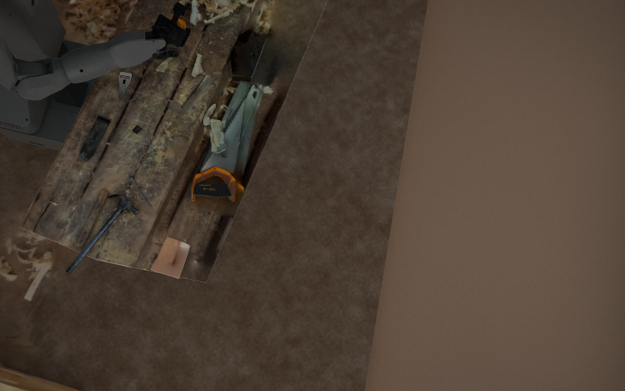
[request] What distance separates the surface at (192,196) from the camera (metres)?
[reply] 2.26 m.
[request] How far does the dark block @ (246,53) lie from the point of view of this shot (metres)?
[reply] 2.40 m.
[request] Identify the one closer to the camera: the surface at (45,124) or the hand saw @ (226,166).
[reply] The hand saw @ (226,166).
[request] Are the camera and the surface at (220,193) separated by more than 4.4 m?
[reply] No.
